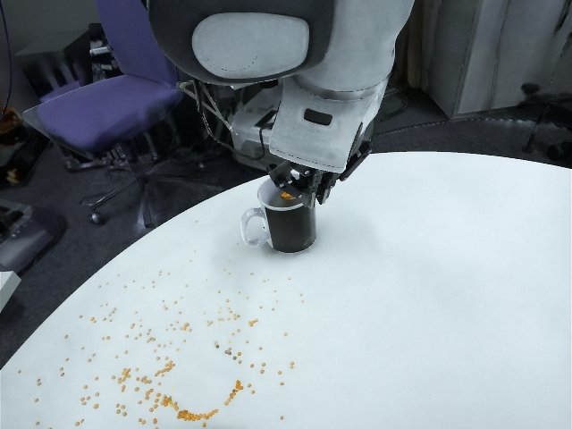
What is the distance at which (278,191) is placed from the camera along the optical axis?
617mm

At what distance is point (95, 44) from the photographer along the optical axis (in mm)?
1798

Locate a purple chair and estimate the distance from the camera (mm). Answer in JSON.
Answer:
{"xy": [79, 113], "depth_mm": 1500}

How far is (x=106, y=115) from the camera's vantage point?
57.36 inches

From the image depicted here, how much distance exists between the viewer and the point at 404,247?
1.937 feet

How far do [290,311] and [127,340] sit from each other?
23.1 centimetres

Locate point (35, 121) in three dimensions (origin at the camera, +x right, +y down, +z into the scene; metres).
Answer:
(-1.023, -0.378, 1.516)

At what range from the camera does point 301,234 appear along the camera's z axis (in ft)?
1.893

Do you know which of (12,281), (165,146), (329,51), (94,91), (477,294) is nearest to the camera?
(329,51)

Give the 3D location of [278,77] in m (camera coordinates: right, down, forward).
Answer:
(-0.005, -0.089, 0.242)

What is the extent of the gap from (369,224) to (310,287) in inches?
6.40

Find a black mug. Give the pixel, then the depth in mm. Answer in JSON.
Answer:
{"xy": [286, 228], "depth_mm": 562}

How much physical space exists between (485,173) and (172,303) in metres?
0.604

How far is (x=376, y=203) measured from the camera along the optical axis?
67.4cm

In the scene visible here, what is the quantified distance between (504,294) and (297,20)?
47.2cm

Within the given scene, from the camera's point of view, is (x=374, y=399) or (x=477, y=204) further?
(x=477, y=204)

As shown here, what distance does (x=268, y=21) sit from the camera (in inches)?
8.23

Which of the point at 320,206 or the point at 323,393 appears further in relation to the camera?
the point at 320,206

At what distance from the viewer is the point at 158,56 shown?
4.956 feet
